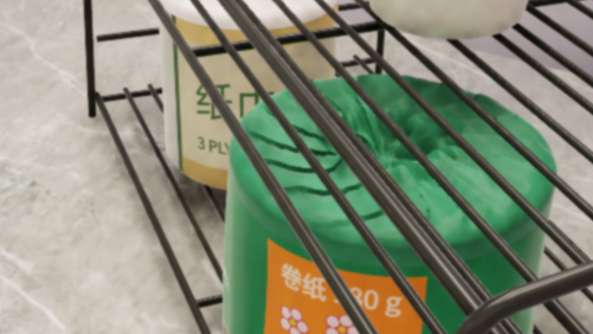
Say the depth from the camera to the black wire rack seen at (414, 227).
23.6 centimetres.

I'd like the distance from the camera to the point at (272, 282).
33.6 centimetres.

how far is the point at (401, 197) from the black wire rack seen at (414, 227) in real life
5.7 centimetres.

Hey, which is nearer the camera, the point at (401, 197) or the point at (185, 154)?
The point at (401, 197).

